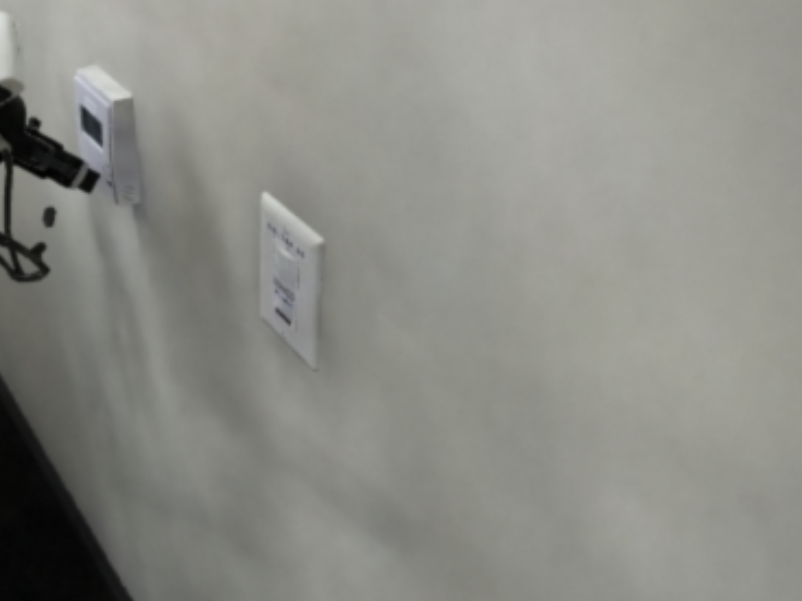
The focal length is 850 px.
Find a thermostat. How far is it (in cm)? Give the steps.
Location: (116, 134)
Endpoints: (101, 70), (113, 203)
Span in the image = √((113 − 101)² + (203 − 70)²) = 134 px
Physical span ≈ 12.7 cm
Distance from the camera = focal length × physical span ÷ span in the image = 850 × 12.7 ÷ 134 = 80.6 cm
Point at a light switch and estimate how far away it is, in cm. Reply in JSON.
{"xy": [280, 245], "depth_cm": 61.1}
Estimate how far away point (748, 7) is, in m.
0.293
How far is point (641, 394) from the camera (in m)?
0.385
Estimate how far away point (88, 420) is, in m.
1.304
